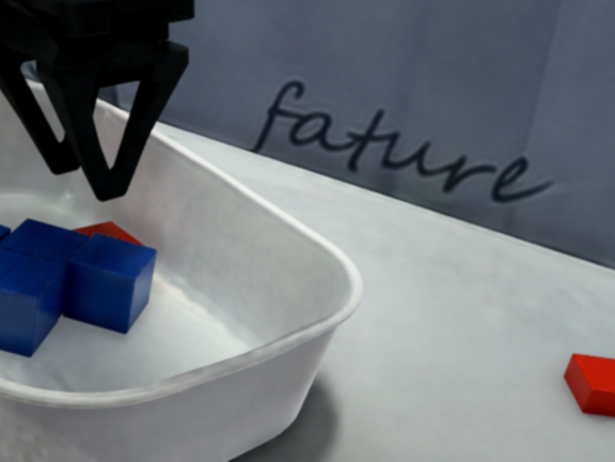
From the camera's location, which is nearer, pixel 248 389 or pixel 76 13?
pixel 248 389

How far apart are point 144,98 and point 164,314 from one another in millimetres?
104

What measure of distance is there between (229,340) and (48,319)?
85 millimetres

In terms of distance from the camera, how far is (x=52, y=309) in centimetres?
42.3

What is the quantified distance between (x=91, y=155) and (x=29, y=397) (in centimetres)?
16.6

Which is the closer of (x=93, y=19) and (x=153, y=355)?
(x=93, y=19)

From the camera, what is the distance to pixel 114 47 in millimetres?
406

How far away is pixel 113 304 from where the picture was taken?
0.433 m

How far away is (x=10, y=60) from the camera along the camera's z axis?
446 mm

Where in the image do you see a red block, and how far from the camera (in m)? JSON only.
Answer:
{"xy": [603, 397], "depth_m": 0.464}

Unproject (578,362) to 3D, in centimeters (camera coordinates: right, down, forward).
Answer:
(13.9, 6.7, 48.2)

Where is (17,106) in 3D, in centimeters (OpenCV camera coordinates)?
(-13.8, -5.9, 45.5)

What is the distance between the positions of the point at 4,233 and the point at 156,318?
8.0 centimetres

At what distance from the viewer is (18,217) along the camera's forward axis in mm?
515

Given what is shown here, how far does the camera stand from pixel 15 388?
0.295 metres

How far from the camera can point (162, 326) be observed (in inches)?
17.80

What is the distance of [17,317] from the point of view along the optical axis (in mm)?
401

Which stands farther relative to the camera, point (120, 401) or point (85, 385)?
point (85, 385)
